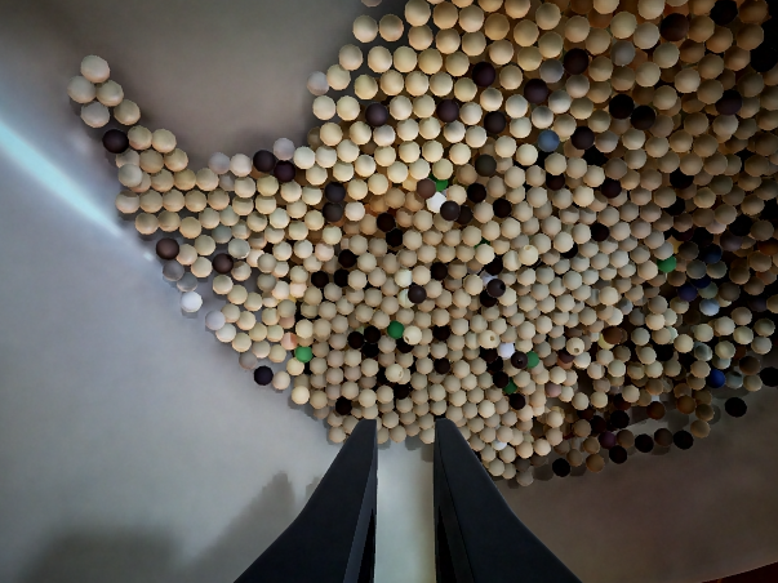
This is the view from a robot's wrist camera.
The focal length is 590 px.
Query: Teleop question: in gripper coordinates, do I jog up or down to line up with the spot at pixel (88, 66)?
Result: Up.
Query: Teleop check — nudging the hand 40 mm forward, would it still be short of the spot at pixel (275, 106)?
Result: Yes.
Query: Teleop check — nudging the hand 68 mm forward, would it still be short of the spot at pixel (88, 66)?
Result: No.
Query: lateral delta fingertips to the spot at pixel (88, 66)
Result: 6.7 cm to the left.
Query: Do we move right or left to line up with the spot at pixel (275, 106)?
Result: Left.
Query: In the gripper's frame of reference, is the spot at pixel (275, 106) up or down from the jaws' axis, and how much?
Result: 4.7 cm up.
